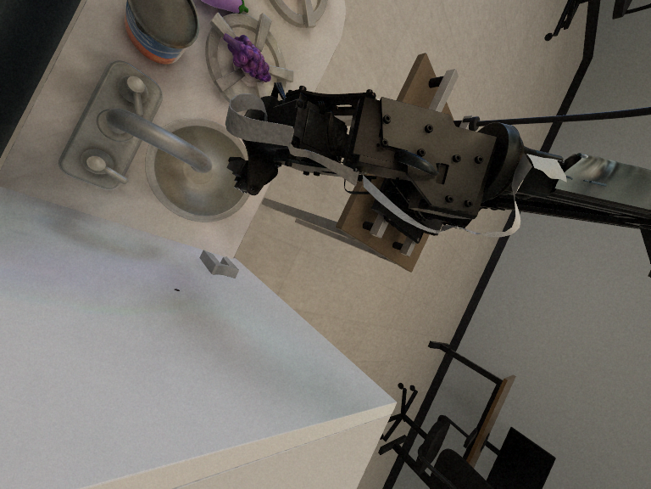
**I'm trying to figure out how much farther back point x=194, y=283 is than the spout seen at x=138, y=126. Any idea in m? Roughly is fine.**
0.05 metres behind.

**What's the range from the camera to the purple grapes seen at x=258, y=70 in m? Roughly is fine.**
Roughly 0.37 metres from the viewpoint.

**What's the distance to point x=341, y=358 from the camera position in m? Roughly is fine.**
It's about 0.26 metres away.

